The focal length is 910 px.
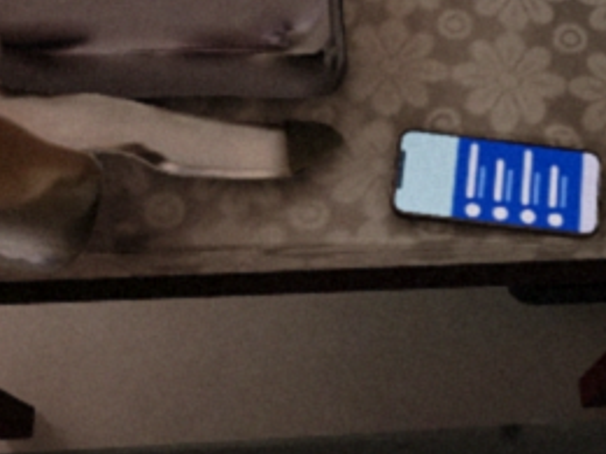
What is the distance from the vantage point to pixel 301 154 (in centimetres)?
73.1

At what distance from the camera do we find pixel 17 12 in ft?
2.42

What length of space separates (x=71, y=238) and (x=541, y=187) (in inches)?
13.86

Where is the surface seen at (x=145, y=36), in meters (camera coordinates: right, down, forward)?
(-0.113, -0.142, 0.724)

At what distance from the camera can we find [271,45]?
2.345 ft

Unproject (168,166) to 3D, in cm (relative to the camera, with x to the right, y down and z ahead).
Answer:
(-9.6, -4.4, 71.1)

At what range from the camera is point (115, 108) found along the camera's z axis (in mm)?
709

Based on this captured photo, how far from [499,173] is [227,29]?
0.24m

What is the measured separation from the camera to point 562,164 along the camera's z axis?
0.72m

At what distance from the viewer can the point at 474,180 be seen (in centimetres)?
71.8

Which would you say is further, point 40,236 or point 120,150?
point 120,150

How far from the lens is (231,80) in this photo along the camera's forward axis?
0.74 m

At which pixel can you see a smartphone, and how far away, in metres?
[530,171], 0.718 metres

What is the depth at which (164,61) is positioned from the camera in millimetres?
724

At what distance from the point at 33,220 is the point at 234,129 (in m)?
0.16

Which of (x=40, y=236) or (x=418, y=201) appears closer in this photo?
(x=40, y=236)

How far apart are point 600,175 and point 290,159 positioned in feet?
0.81
